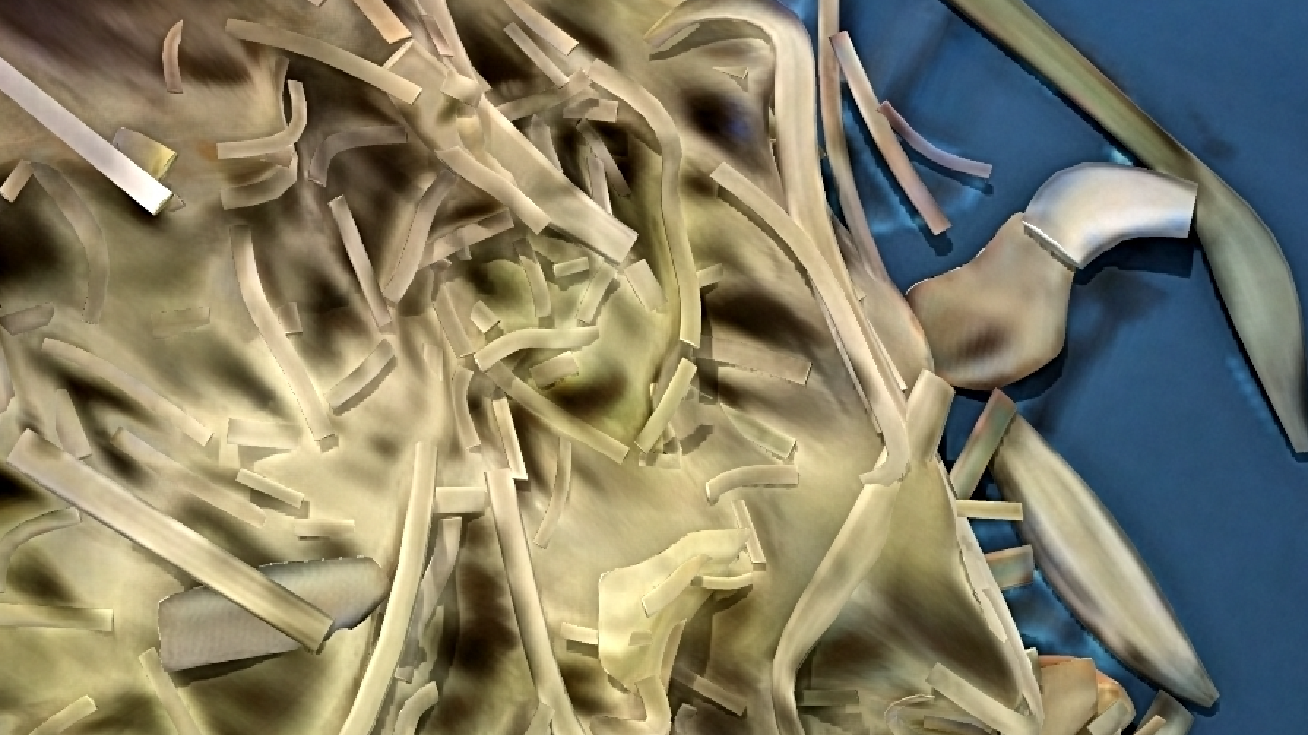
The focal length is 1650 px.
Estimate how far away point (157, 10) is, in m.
0.299
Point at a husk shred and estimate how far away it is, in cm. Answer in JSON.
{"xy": [1061, 221], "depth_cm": 32.6}
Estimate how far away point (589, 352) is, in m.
0.306
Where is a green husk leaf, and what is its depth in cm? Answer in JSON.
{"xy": [1272, 320], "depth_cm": 31.7}
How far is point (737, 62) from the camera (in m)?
0.318
